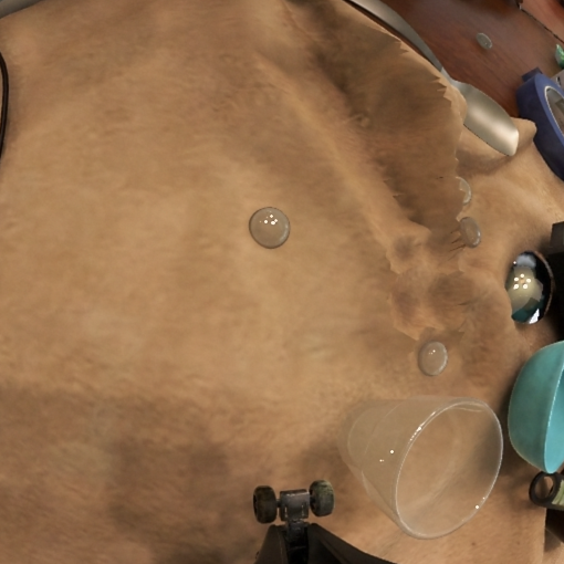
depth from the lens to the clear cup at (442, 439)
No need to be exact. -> Around 13 centimeters.
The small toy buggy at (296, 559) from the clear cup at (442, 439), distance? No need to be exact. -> Around 8 centimeters.
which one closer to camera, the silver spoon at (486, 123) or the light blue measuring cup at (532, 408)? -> The light blue measuring cup.
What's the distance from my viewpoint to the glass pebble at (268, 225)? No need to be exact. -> Around 14 centimeters.
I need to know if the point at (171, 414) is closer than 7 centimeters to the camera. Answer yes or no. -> No.
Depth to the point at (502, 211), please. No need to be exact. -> Around 19 centimeters.
